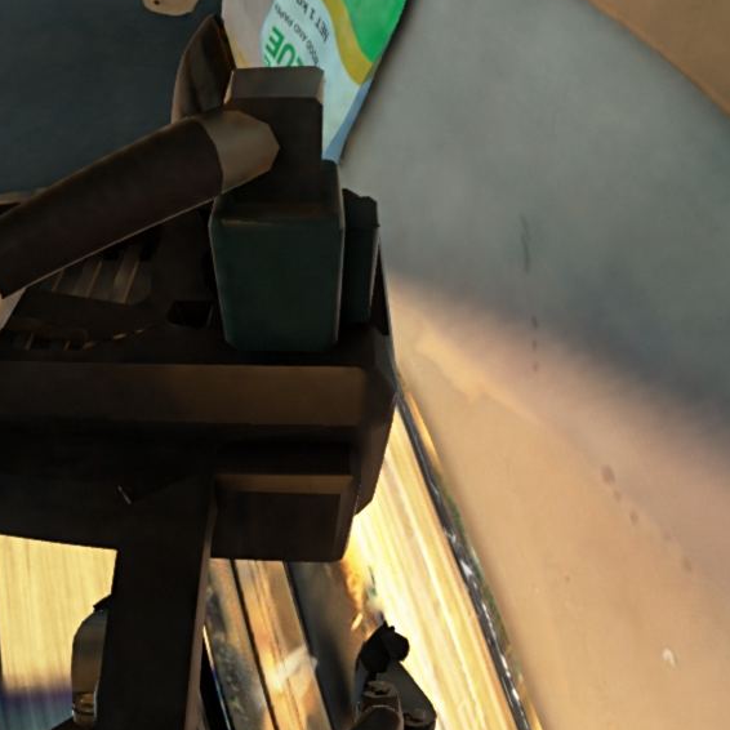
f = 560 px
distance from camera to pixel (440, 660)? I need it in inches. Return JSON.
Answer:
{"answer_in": 10.3}
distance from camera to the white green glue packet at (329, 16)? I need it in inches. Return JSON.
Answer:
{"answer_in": 12.1}
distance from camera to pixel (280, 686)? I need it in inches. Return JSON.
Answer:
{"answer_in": 9.6}
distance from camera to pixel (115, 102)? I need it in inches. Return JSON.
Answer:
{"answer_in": 58.9}
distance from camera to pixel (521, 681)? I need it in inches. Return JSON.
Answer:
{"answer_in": 9.7}
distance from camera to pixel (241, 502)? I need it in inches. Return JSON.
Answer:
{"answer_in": 2.0}
